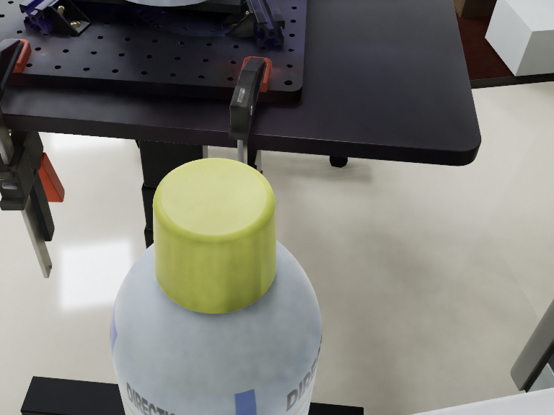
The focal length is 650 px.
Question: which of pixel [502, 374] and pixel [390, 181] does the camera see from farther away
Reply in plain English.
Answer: Seen from the camera, of pixel [502, 374] and pixel [390, 181] the further one is pixel [390, 181].

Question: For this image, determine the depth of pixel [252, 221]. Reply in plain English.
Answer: Along the camera's viewing axis, pixel [252, 221] is 0.16 m out.

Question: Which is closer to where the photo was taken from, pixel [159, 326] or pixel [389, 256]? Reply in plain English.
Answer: Pixel [159, 326] and pixel [389, 256] differ in depth, and the closer of them is pixel [159, 326].

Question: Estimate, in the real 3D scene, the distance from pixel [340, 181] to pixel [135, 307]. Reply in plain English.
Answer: A straight line from pixel [340, 181] to pixel [135, 307] would be 1.53 m long.

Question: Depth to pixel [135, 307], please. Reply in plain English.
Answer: The z-distance from the camera to pixel [135, 307] is 0.18 m.

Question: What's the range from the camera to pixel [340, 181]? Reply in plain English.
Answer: The distance from the camera to pixel [340, 181] comes out to 1.70 m.

